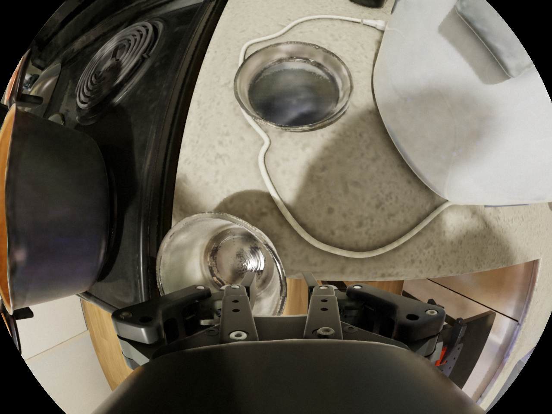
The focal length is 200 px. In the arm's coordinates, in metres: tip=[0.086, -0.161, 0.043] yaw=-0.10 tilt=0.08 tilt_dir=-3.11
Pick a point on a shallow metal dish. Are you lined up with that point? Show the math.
Shallow metal dish: at (280, 92)
Where the gripper would land: (279, 280)
Offset right in the picture ~ -0.001 m
Offset up in the picture ~ 0.200 m
Picture right, in the arm's axes = (cos(yaw), sin(yaw)) = (cos(-0.10), sin(-0.10)) = (0.995, -0.100)
Picture up, in the arm's axes = (-sin(yaw), cos(yaw)) = (0.100, 0.995)
Move = offset right * picture right + offset up * picture up = -0.001 * (0.995, -0.100) + 0.200 * (0.100, 0.995) = (0.019, 0.199) m
New position = tip + move = (0.086, -0.161) + (0.019, 0.199) = (0.105, 0.038) m
Distance to move = sqrt(0.019**2 + 0.199**2) = 0.200 m
Lined up (within 0.02 m)? 0.200 >= 0.02, so no
